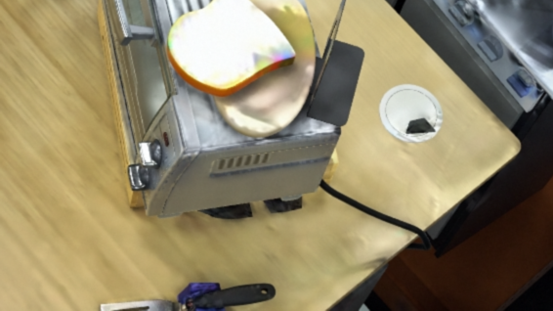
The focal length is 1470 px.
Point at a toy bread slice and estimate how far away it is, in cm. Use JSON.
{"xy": [222, 30], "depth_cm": 177.0}
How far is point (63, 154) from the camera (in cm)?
197.9
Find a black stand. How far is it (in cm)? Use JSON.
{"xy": [342, 75], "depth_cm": 181.9}
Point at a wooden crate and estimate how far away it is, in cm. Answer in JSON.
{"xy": [127, 151], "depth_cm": 192.2}
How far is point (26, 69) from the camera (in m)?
2.026
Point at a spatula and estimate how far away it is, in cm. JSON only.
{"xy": [203, 296], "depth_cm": 187.3}
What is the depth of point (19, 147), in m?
1.972
